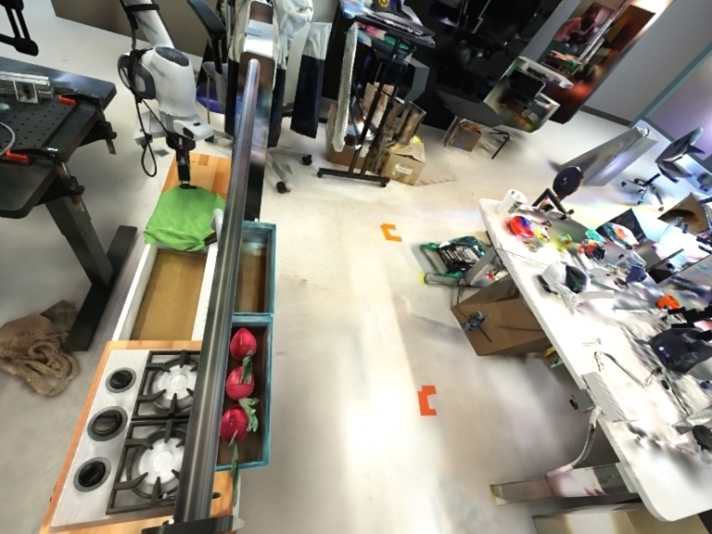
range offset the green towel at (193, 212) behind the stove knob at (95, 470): 0.422 m
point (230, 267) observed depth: 0.295 m
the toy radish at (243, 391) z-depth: 0.552 m
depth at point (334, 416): 1.270 m
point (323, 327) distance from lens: 1.501 m
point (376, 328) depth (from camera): 1.588 m
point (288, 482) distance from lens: 1.093 m
